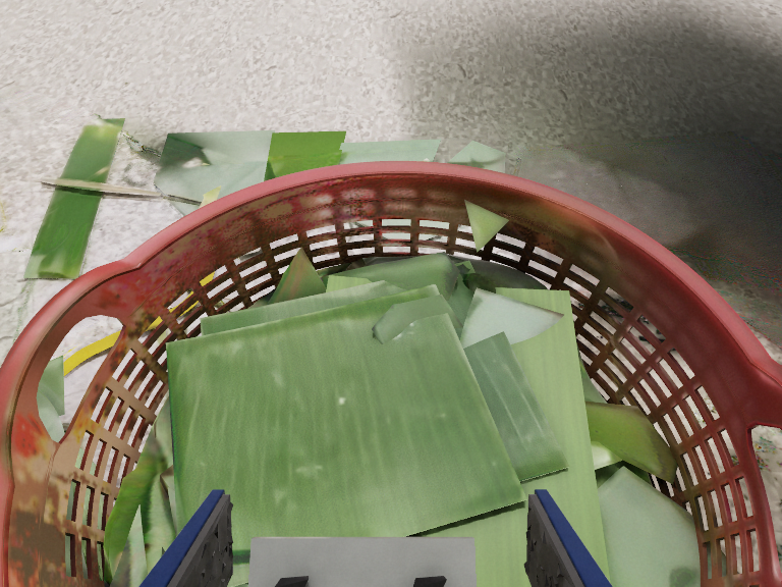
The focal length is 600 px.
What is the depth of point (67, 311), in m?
0.359
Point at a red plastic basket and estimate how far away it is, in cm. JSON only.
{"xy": [625, 260], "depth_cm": 44.0}
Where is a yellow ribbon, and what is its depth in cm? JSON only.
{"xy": [88, 351], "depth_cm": 61.7}
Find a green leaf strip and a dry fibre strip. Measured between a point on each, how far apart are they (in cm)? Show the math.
Green leaf strip: at (64, 220), depth ≈ 73.7 cm
Dry fibre strip: at (96, 185), depth ≈ 76.6 cm
Difference in the image plane ≈ 5.4 cm
Depth difference = 76.6 − 73.7 = 2.9 cm
Straight-line distance = √(difference in the image plane² + depth difference²) = √(5.4² + 2.9²) = 6.1 cm
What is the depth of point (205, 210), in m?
0.438
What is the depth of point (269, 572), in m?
0.071
